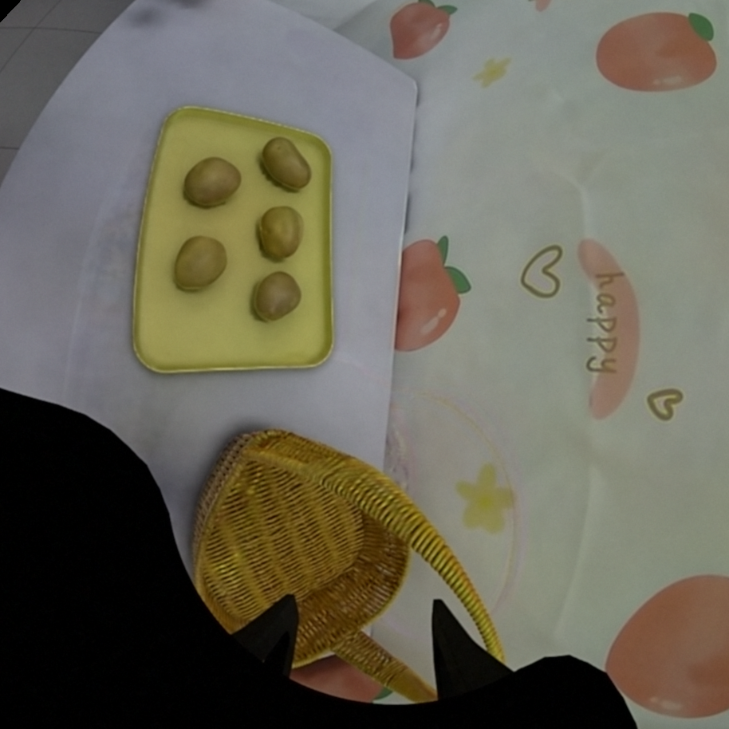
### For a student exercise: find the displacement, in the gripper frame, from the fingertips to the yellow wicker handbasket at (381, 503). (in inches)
Right 0.2 in, up 0.2 in, forward 2.9 in.

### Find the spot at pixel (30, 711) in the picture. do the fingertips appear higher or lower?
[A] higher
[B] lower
[A]

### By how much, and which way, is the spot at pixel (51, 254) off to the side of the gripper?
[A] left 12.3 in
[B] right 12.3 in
[A]

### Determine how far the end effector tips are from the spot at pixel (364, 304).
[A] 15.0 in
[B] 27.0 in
[A]

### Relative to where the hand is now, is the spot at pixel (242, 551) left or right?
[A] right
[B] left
[B]

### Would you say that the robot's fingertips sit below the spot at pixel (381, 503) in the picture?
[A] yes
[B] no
[A]

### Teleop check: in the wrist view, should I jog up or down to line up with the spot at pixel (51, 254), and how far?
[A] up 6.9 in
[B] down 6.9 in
[A]

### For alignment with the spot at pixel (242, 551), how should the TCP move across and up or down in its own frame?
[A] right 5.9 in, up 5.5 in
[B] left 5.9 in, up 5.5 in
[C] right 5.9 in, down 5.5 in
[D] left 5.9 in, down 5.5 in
[D]

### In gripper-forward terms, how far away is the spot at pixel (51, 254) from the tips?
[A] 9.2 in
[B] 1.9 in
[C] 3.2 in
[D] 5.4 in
[D]

